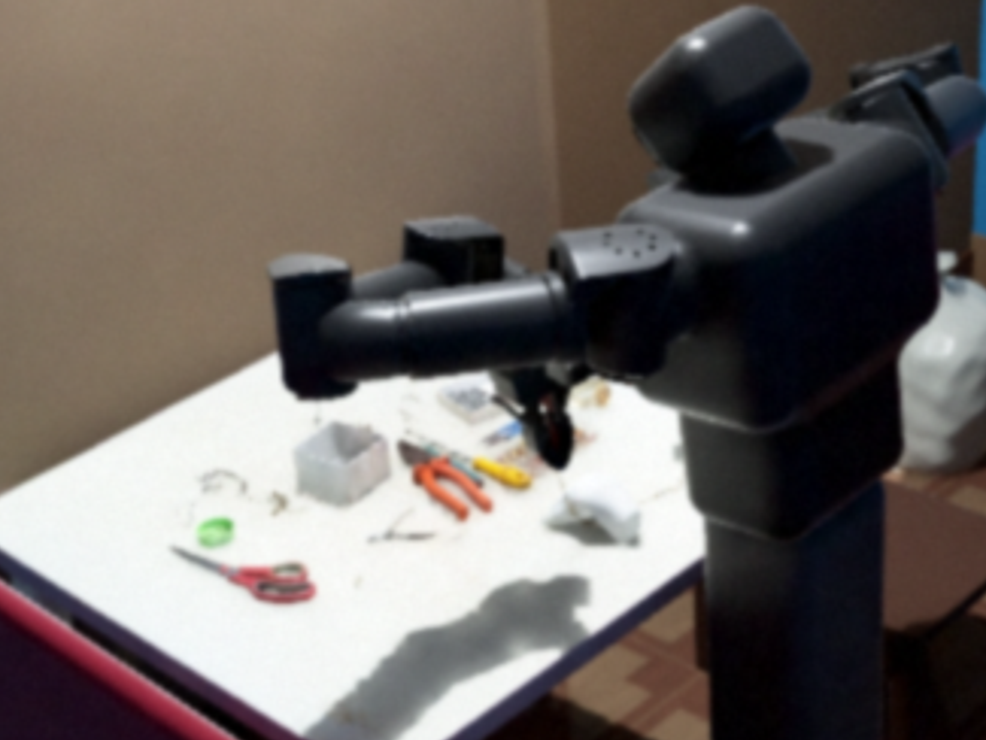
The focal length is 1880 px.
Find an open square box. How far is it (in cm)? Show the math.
Pixel: (374, 462)
Edges: (295, 446), (390, 477)
Size in the image = √((390 − 295)² + (477 − 446)²) = 100 px
Actual size ≈ 13.3 cm
Depth = focal length × actual size / size in the image = 1880 × 13.3 / 100 = 250.0 cm
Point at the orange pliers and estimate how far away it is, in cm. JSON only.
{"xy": [438, 468], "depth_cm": 245.4}
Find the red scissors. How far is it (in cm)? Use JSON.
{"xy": [268, 580], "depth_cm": 228.6}
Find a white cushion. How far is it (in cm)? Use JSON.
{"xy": [587, 501], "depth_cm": 227.2}
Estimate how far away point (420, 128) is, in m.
2.92
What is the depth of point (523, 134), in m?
3.08
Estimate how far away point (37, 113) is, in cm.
247.0
